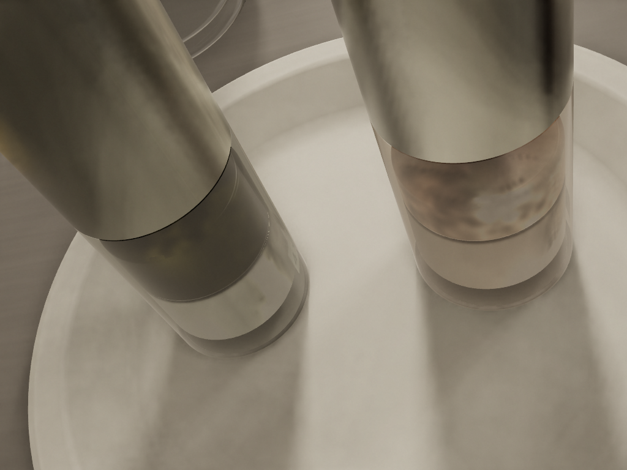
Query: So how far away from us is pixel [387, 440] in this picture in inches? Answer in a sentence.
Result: Along the camera's viewing axis, pixel [387, 440] is 8 inches out.
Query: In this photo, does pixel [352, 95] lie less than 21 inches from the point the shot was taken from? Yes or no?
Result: yes
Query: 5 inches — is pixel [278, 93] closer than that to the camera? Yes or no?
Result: no
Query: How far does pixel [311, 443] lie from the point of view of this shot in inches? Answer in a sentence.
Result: The depth of pixel [311, 443] is 8 inches.
